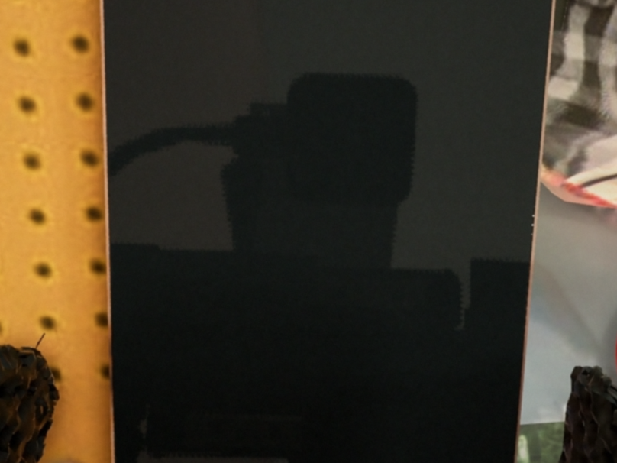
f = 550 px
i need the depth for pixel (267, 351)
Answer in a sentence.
As far as I can tell, pixel (267, 351) is 97 mm from the camera.
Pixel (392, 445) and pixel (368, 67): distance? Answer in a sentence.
The distance from pixel (392, 445) to pixel (368, 67) is 66 mm.
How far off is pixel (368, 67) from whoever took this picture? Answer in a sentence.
In camera coordinates, pixel (368, 67) has a depth of 89 mm.
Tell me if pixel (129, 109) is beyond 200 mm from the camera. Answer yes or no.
No.
